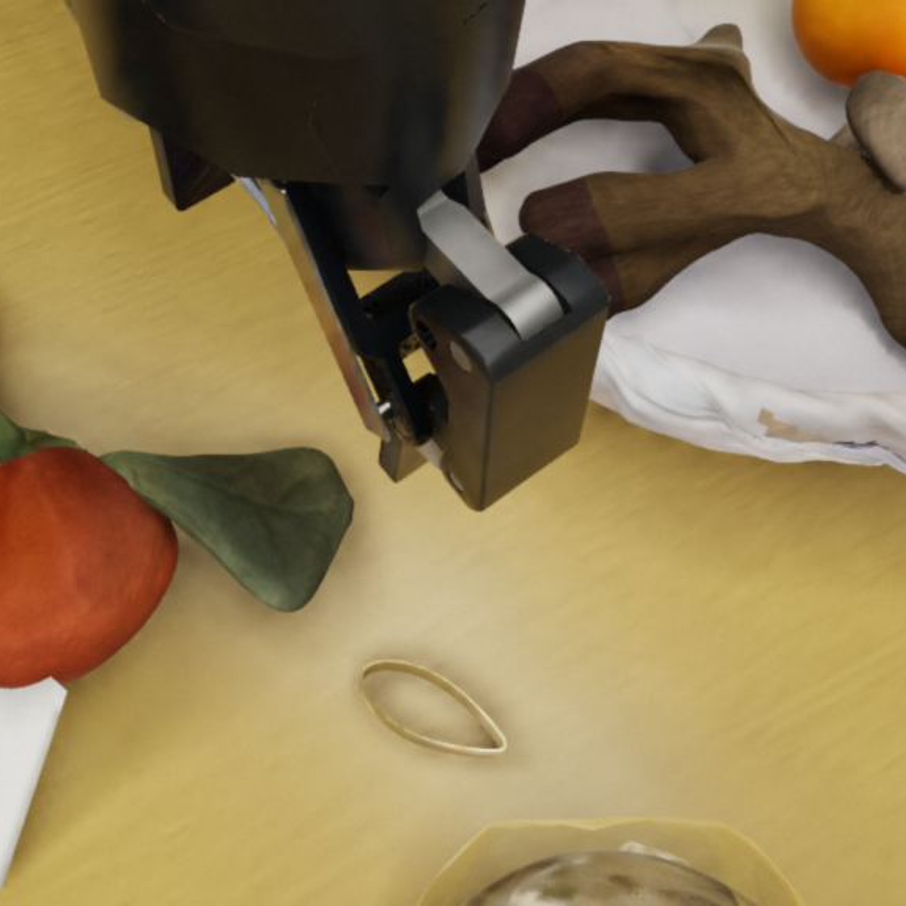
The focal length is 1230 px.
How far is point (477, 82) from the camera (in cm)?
18.6
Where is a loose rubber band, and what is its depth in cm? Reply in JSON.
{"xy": [485, 719], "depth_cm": 40.1}
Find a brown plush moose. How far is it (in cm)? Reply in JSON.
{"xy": [898, 148], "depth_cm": 45.2}
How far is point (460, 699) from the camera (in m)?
0.41
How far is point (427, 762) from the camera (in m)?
0.40
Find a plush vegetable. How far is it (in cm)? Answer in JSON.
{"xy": [38, 529], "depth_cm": 34.7}
